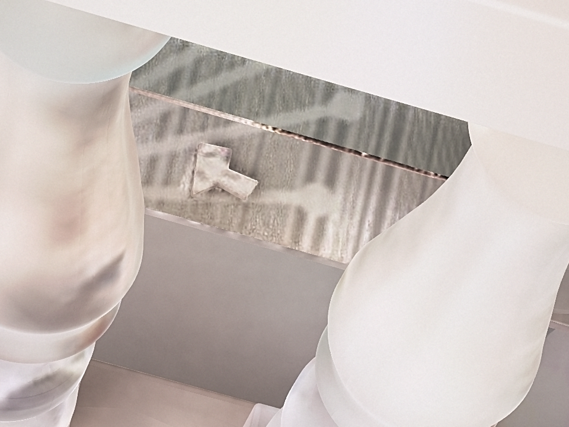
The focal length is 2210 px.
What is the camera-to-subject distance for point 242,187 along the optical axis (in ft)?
3.94

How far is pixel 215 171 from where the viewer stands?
3.942 ft

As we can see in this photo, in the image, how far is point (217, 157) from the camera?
1.21 metres

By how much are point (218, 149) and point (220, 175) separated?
0.02 metres

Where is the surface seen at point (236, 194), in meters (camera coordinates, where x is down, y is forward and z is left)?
(-0.010, 1.200, 0.026)

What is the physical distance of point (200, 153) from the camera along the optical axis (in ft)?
3.95

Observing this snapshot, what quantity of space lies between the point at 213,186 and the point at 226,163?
15 mm

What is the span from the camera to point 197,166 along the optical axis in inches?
47.26

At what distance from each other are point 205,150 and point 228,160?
14mm

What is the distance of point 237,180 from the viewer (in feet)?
3.94

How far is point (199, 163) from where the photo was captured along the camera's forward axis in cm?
120.1

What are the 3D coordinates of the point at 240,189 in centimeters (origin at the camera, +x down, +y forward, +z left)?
(-1.3, 120.0, 2.4)

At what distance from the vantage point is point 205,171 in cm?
120.0

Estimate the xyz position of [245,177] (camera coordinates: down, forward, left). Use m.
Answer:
(-0.020, 1.204, 0.021)

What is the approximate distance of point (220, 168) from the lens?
3.946 ft

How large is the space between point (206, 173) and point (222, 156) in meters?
0.01
